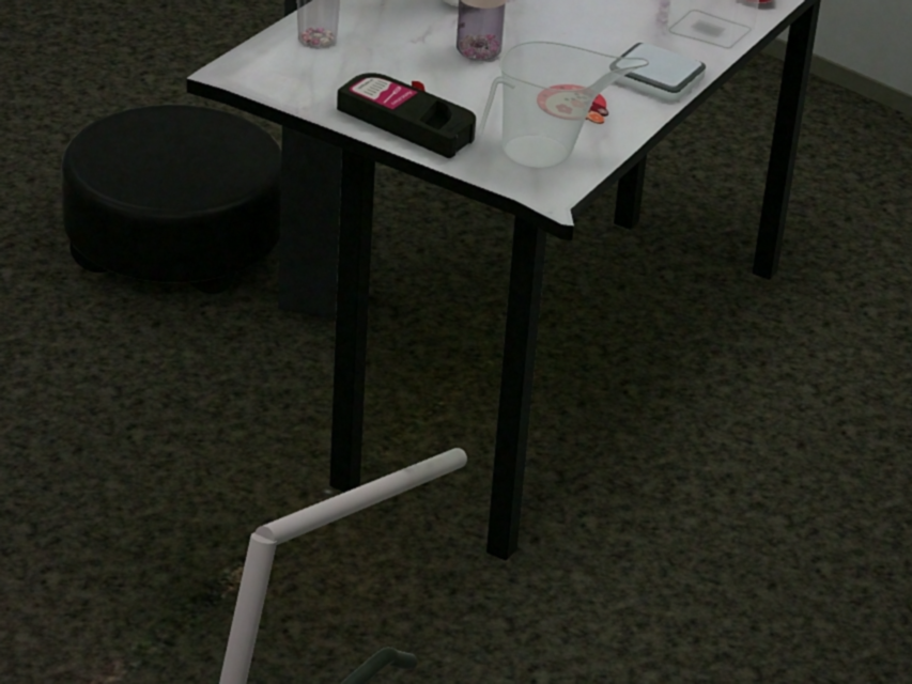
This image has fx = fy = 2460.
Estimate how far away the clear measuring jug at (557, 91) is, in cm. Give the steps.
Real size ≈ 16.8 cm
Endpoints: (508, 49), (586, 116)
Size in the image = √((586 − 508)² + (116 − 49)²) = 103 px
Distance = focal length × real size ÷ size in the image = 2460 × 16.8 ÷ 103 = 401.2 cm
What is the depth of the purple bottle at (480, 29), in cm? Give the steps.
Real size ≈ 7.7 cm
Endpoints: (457, 27), (503, 31)
Size in the image = √((503 − 457)² + (31 − 27)²) = 46 px
Distance = focal length × real size ÷ size in the image = 2460 × 7.7 ÷ 46 = 411.8 cm
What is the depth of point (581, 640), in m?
4.168
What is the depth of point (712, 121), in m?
5.676
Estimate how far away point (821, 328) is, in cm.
500.6
